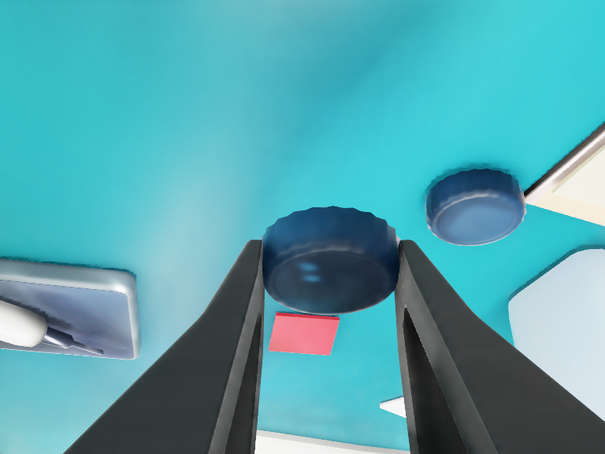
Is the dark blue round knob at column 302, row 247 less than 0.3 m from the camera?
Yes
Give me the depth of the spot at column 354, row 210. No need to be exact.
0.14 m
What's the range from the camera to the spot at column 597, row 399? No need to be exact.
0.22 m
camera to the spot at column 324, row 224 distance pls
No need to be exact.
0.13 m
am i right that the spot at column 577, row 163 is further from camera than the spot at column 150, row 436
Yes
